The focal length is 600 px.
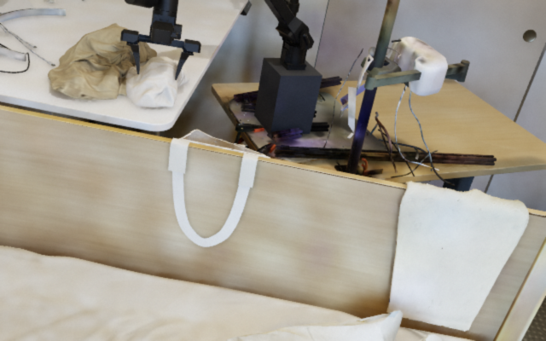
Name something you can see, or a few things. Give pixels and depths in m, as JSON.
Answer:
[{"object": "towel", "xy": [449, 239], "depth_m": 1.292}, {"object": "crumpled white cloth", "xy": [157, 75], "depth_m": 1.440}, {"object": "tote bag", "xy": [251, 164], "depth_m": 1.272}, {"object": "crumpled brown cloth", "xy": [88, 61], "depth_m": 1.509}]

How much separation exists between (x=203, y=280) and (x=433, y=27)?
1.795 m

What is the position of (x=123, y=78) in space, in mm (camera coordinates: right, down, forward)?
(-381, -235, 1514)

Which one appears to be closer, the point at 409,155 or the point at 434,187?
the point at 434,187

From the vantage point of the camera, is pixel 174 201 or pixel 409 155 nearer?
pixel 174 201

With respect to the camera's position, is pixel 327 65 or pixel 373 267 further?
pixel 327 65

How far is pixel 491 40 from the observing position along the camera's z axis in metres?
2.711

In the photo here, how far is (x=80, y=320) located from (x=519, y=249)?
37.84 inches

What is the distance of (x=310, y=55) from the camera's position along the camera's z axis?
9.316 feet

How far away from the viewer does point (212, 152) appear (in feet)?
4.196

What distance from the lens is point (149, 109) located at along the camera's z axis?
1427 mm

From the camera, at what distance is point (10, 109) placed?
4.231 ft

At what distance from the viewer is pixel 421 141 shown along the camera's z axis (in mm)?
2020

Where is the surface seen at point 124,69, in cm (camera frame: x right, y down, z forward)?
(-37.6, -25.7, 151.3)

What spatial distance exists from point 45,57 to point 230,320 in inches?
33.83

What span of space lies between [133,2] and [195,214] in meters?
0.496

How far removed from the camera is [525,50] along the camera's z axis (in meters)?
2.718

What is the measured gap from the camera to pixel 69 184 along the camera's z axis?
136.3 centimetres
